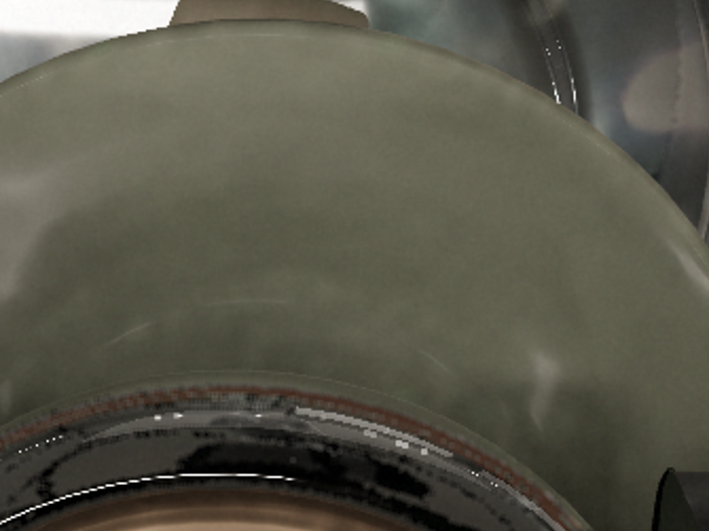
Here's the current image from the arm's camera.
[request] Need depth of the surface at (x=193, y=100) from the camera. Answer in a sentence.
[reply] In camera coordinates, the surface at (x=193, y=100) has a depth of 3.0 inches.
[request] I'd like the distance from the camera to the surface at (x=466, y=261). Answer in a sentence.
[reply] The camera sees the surface at (x=466, y=261) at a depth of 3.2 inches.
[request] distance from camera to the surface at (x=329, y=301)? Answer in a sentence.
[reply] The surface at (x=329, y=301) has a depth from the camera of 3.1 inches.
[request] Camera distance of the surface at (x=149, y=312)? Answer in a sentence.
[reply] The z-distance from the camera to the surface at (x=149, y=312) is 3.1 inches.
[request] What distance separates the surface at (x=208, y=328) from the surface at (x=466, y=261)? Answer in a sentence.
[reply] The segment joining the surface at (x=208, y=328) and the surface at (x=466, y=261) has a length of 0.7 inches.
